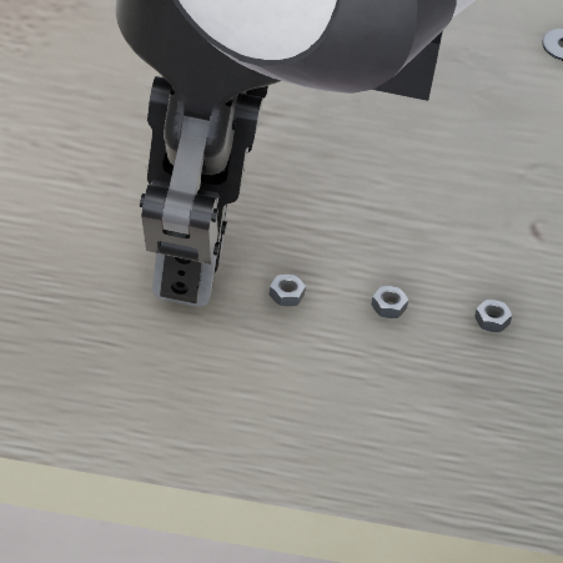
the loose nut at 497,310 distance from lens - 118cm
